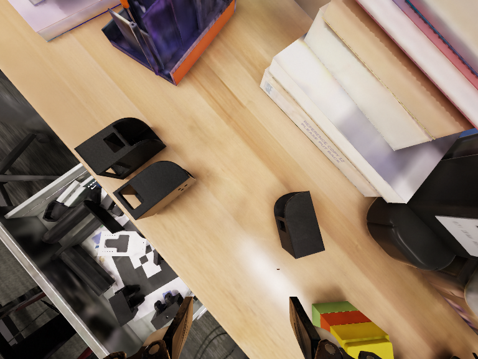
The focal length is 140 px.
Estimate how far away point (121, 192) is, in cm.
17.7
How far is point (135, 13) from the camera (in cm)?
21.2
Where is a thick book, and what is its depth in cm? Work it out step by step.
Position in the image: (396, 123)
Edge pixels: (314, 18), (410, 145)
Apparent size = sqrt((410 - 314)^2 + (145 - 18)^2) = 159 px
Real size: about 20.8 cm
Distance = focal length * real size / apparent size = 140 * 20.8 / 159 = 18.3 cm
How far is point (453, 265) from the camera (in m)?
0.208
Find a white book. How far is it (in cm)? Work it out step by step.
Position in the image: (310, 81)
Edge pixels: (279, 52), (430, 171)
Apparent size = sqrt((430 - 279)^2 + (171 - 52)^2) = 192 px
Real size: about 28.1 cm
Distance = focal length * real size / apparent size = 140 * 28.1 / 192 = 20.5 cm
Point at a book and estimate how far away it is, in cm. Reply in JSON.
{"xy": [417, 37], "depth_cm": 12.4}
